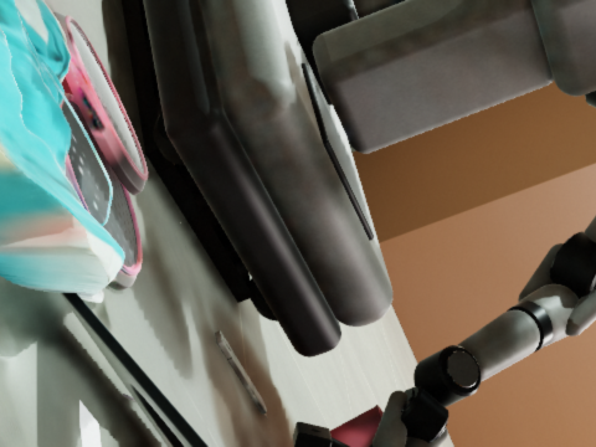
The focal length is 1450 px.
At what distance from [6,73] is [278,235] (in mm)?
738

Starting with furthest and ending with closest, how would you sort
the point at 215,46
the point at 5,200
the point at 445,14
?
the point at 445,14
the point at 215,46
the point at 5,200

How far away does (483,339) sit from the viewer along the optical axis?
1.78m

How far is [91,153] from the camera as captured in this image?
1.40 metres

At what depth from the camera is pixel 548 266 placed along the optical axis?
75.54 inches

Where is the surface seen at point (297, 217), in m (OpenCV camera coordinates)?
(-0.001, -0.007, 1.772)

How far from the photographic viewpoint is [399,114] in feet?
6.24

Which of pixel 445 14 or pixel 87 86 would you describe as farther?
pixel 445 14

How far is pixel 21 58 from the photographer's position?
1150 mm

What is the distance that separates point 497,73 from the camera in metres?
1.88

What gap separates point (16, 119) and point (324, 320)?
909mm

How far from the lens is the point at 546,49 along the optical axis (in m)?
1.85

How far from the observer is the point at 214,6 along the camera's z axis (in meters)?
1.75

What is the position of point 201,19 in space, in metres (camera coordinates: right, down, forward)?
(-0.117, -0.248, 1.755)

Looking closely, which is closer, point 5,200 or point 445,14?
point 5,200

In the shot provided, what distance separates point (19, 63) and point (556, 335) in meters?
0.94

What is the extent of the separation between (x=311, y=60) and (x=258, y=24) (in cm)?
26.3
